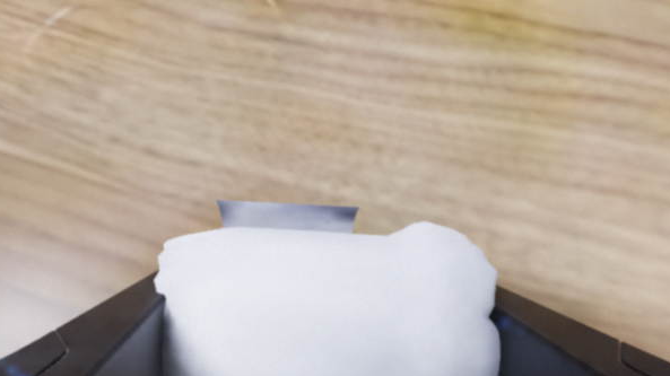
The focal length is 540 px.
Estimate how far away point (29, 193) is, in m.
0.138
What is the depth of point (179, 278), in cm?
8.9
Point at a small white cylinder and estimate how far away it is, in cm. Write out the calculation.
Position in the image: (236, 298)
Opposite edges: (166, 300), (491, 320)
Size in pixels = √((491 − 166)² + (320 − 300)²) = 326 px
True size ≈ 5.1 cm
Distance from the camera = focal length × true size / size in pixels = 540 × 5.1 / 326 = 8.4 cm
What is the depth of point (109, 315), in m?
0.079
